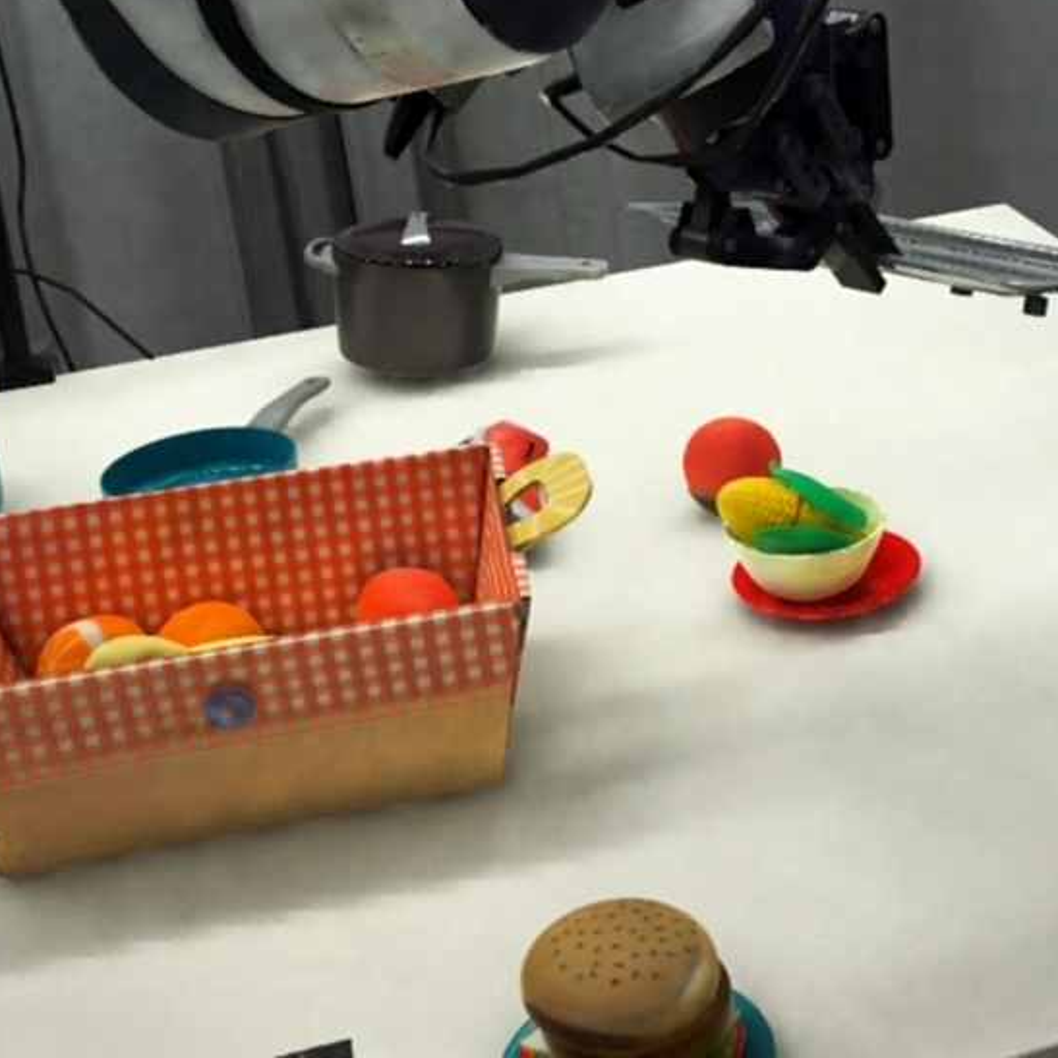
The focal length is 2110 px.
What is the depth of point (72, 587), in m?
1.022
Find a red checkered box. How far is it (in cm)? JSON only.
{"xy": [418, 732], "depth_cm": 91.4}
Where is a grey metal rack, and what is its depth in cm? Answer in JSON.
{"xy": [969, 279], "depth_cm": 83.0}
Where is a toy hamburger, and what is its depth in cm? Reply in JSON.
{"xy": [650, 956], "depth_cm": 71.4}
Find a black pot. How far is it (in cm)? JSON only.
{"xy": [428, 339], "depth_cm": 139.3}
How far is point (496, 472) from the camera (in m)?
1.019
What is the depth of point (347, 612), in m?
1.047
